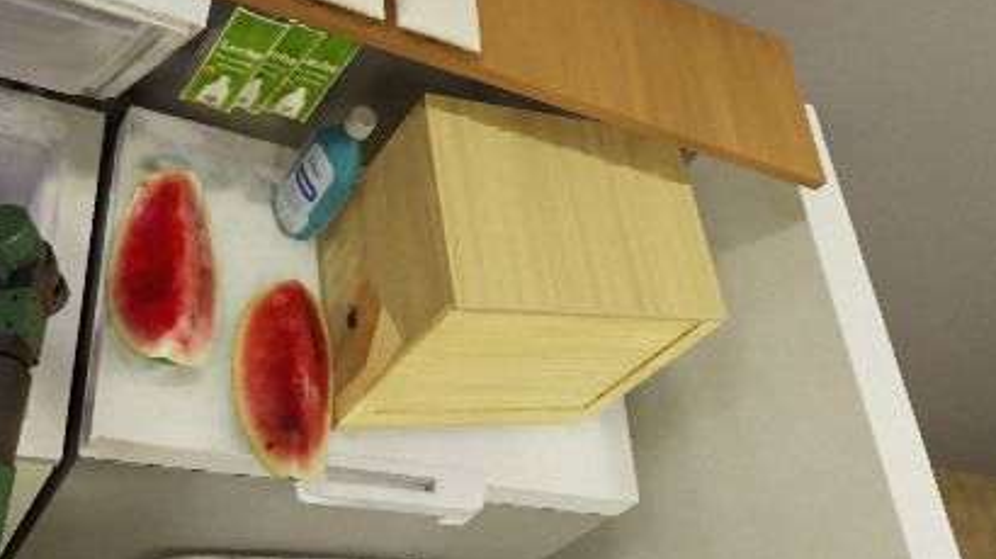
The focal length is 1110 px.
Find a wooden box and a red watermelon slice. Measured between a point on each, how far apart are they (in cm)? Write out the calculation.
Wooden box: at (501, 253), depth ≈ 131.7 cm
Red watermelon slice: at (292, 421), depth ≈ 135.2 cm
Offset in the image plane ≈ 32.7 cm
Depth offset = 135.2 - 131.7 = 3.5 cm
Straight-line distance = √(offset in the image plane² + depth offset²) = √(32.7² + 3.5²) = 32.9 cm
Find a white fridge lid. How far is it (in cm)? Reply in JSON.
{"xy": [44, 8], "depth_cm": 110.9}
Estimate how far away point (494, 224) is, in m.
1.334
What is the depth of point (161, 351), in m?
1.312
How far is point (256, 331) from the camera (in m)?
1.435
